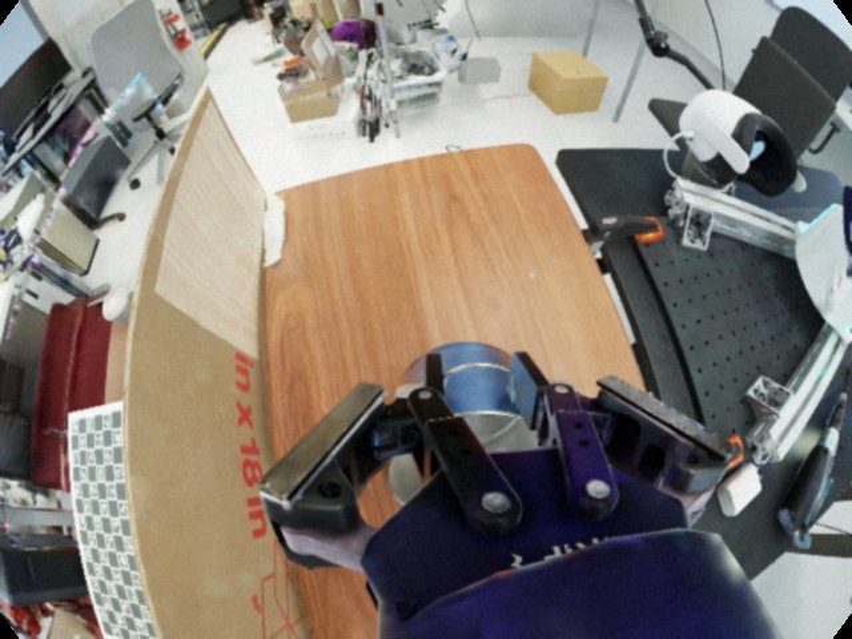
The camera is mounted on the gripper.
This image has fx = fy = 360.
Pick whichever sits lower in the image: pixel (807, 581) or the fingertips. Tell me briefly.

In the image, pixel (807, 581) appears lower than the fingertips.

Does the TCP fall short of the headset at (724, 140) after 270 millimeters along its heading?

Nope.

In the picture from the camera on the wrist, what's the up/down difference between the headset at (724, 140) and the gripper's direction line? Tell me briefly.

Move 182 millimeters up.

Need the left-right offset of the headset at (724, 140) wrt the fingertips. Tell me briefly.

It's 307 millimeters right.

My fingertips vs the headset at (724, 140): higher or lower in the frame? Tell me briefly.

The fingertips are lower in the frame.

